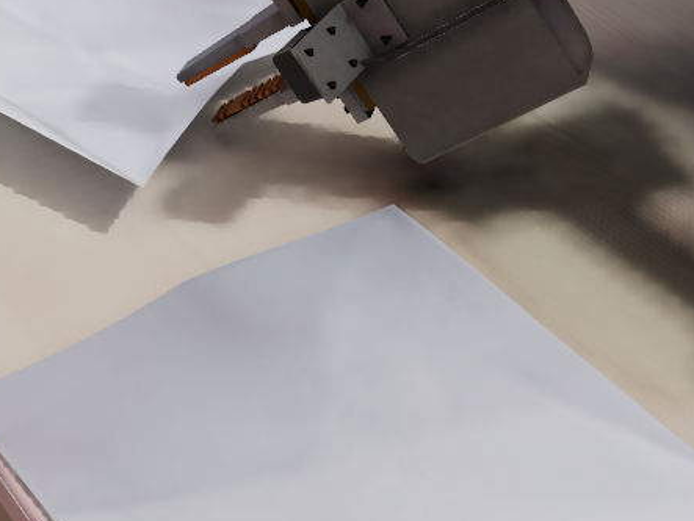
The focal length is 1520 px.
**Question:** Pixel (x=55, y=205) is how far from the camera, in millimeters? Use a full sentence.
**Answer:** The picture puts pixel (x=55, y=205) at a depth of 663 millimeters.

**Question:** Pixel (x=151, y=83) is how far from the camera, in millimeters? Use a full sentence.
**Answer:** The picture puts pixel (x=151, y=83) at a depth of 733 millimeters.

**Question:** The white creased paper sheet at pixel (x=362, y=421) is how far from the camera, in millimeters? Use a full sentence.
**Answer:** The picture puts the white creased paper sheet at pixel (x=362, y=421) at a depth of 572 millimeters.

